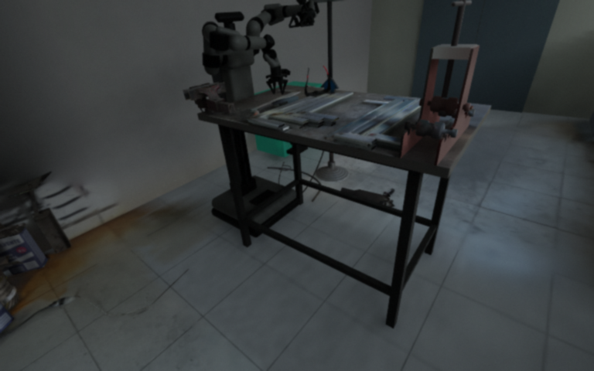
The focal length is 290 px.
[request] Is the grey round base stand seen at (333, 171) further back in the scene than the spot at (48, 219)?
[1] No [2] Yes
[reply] [2] Yes
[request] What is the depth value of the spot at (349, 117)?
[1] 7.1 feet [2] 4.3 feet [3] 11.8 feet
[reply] [2] 4.3 feet
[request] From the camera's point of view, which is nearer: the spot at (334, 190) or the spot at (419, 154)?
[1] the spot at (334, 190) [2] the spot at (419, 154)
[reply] [2] the spot at (419, 154)
